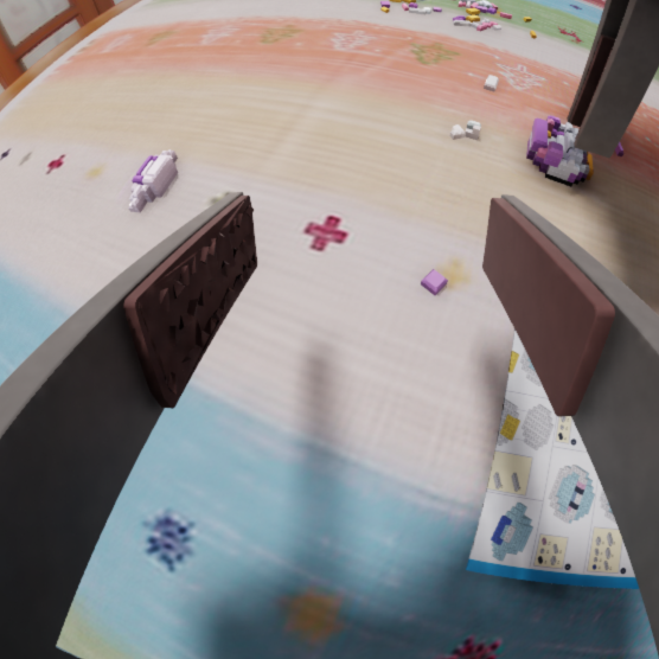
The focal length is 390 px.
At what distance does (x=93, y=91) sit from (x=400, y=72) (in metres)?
0.285

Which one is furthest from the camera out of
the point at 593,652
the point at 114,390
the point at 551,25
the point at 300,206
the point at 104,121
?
the point at 551,25

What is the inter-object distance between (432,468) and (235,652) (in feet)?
0.337

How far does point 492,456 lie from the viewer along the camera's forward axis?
0.129 meters

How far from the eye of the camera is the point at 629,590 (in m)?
0.097

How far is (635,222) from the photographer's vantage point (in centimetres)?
16.3

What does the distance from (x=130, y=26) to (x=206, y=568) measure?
1.875 feet

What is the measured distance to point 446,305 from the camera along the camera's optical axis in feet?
0.509

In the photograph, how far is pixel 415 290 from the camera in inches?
6.26

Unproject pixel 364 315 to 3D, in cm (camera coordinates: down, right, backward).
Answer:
(-0.5, 1.4, -15.7)

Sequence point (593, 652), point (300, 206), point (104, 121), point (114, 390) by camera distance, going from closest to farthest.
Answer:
1. point (114, 390)
2. point (593, 652)
3. point (300, 206)
4. point (104, 121)

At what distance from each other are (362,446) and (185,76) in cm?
30.5

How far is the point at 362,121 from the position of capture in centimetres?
20.8

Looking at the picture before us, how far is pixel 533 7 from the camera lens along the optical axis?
0.959 ft

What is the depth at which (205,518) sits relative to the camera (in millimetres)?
130

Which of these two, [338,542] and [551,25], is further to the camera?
[551,25]

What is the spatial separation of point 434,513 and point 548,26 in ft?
1.440

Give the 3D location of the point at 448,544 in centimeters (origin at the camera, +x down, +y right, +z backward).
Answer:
(7.5, 4.0, -11.8)

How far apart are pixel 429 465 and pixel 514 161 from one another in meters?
0.166

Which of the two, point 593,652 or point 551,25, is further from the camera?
point 551,25

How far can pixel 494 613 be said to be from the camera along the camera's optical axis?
105 mm

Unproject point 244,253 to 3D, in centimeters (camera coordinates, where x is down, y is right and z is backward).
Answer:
(-1.7, -2.0, -8.8)

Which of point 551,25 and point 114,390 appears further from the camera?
point 551,25
